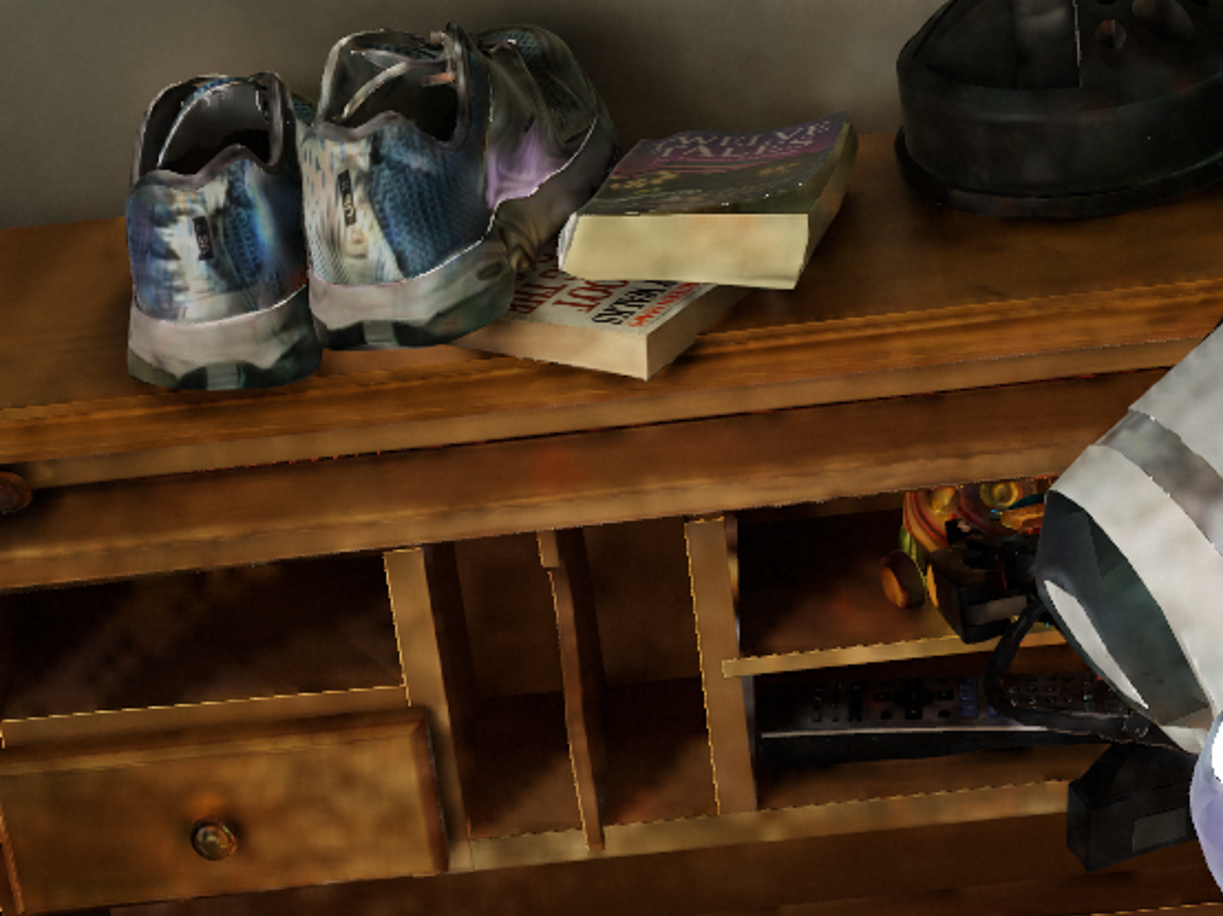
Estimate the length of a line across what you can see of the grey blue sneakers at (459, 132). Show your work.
Real size ≈ 13.8 cm
Edges: (454, 22), (469, 333)
Size in the image = √((469 - 454)² + (333 - 22)²) = 311 px
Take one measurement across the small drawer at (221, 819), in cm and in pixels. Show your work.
Real size ≈ 8.3 cm
Edges: (212, 726), (229, 893)
Size in the image = √((229 - 212)² + (893 - 726)²) = 168 px
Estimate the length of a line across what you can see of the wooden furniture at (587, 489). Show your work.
Real size ≈ 4.2 cm
Edges: (581, 435), (591, 525)
Size in the image = √((591 - 581)² + (525 - 435)²) = 91 px
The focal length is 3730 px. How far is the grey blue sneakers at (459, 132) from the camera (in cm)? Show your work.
Depth = focal length · real size / size in the image = 3730 · 13.8 / 311 = 165.5 cm
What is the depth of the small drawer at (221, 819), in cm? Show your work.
Depth = focal length · real size / size in the image = 3730 · 8.3 / 168 = 184.3 cm
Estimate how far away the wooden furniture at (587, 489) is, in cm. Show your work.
Depth = focal length · real size / size in the image = 3730 · 4.2 / 91 = 172.2 cm
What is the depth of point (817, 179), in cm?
164.2
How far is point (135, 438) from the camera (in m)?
1.62
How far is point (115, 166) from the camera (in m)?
1.85
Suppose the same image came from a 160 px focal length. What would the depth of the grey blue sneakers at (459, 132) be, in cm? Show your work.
Depth = focal length · real size / size in the image = 160 · 13.8 / 311 = 7.1 cm
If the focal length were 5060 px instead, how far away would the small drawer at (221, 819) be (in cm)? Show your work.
Depth = focal length · real size / size in the image = 5060 · 8.3 / 168 = 250.0 cm
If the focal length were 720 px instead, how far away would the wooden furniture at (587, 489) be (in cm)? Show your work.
Depth = focal length · real size / size in the image = 720 · 4.2 / 91 = 33.2 cm
